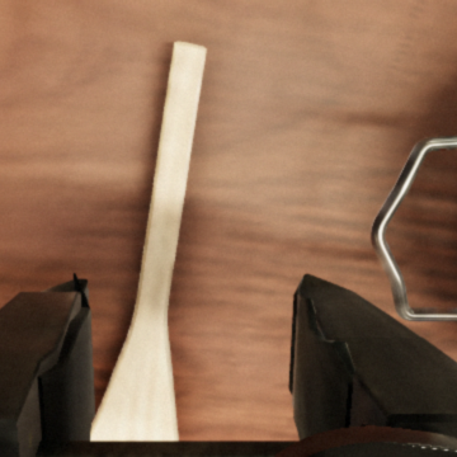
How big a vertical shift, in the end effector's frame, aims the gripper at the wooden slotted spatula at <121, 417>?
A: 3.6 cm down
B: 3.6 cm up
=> A
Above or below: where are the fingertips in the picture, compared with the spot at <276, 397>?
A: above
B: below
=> A
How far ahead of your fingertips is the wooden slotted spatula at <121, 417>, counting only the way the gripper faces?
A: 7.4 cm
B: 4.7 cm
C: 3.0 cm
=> C
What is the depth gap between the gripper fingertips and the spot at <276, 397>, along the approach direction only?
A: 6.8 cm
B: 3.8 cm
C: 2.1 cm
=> B
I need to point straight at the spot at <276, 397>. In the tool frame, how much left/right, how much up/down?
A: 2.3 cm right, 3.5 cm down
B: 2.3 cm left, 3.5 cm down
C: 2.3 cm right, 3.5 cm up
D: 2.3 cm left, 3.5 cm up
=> A
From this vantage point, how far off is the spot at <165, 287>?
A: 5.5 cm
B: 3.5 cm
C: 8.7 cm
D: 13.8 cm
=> D
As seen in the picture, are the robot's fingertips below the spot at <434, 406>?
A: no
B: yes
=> A
